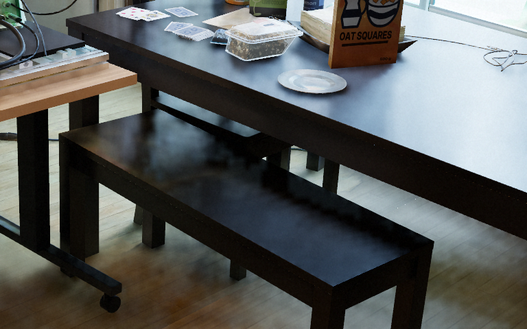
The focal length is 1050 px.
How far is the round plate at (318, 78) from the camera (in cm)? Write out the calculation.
Physical size ≈ 16.8 cm
Edge pixels: (277, 79), (346, 83)
Apparent size = √((346 − 277)² + (83 − 79)²) = 69 px
Depth = focal length × physical size ÷ apparent size = 1050 × 16.8 ÷ 69 = 255.7 cm
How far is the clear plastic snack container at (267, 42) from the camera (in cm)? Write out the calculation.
Physical size ≈ 19.6 cm
Edge pixels: (227, 44), (301, 31)
Apparent size = √((301 − 227)² + (44 − 31)²) = 75 px
Depth = focal length × physical size ÷ apparent size = 1050 × 19.6 ÷ 75 = 274.4 cm
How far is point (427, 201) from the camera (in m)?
3.735
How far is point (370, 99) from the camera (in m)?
2.488
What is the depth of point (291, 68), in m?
2.658
